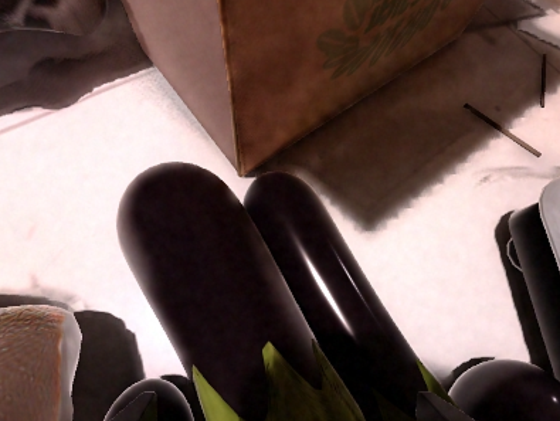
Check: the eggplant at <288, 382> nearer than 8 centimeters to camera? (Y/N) N
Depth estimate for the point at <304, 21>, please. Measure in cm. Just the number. 16.3
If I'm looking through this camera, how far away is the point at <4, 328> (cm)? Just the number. 15.7
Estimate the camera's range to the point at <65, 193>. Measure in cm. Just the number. 25.9
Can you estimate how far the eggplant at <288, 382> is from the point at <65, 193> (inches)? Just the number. 9.9
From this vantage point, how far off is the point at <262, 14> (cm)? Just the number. 14.0
